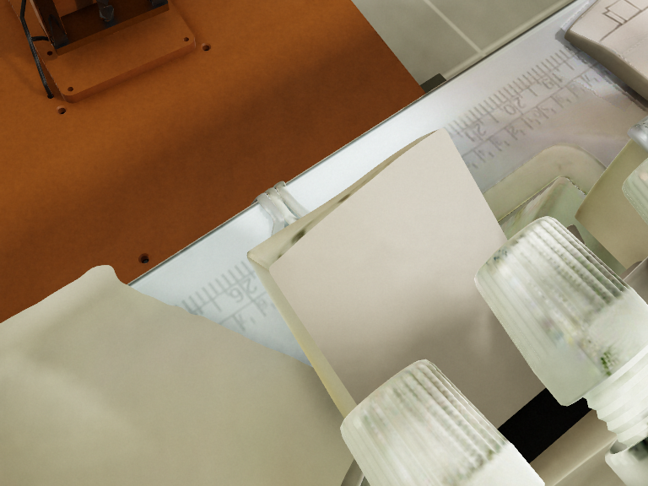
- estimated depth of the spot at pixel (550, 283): 0.106 m
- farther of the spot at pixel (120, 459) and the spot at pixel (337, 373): the spot at pixel (120, 459)
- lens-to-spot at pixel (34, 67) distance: 0.886 m
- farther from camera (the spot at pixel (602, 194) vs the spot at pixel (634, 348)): the spot at pixel (602, 194)
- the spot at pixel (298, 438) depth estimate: 0.269 m
